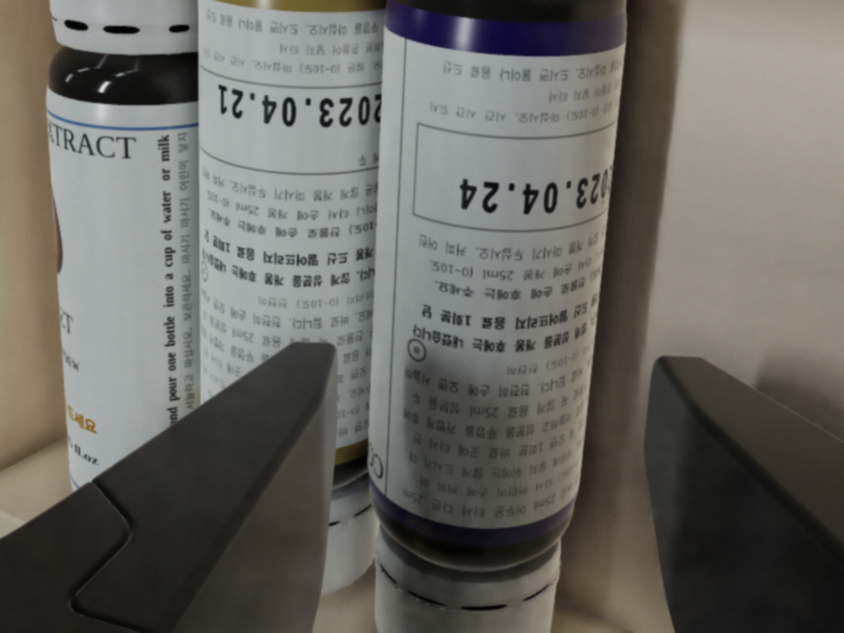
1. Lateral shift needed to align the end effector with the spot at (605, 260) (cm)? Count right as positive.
1.4
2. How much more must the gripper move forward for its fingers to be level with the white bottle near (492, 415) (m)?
0.008
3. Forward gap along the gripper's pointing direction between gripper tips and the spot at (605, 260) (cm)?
2.7
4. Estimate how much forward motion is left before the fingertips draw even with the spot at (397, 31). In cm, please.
1.5
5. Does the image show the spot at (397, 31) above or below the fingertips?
Above.
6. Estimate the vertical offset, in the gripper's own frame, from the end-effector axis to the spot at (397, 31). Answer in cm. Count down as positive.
-3.1
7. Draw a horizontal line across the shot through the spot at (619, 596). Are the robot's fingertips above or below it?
Above.
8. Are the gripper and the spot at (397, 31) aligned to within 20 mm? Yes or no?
No.
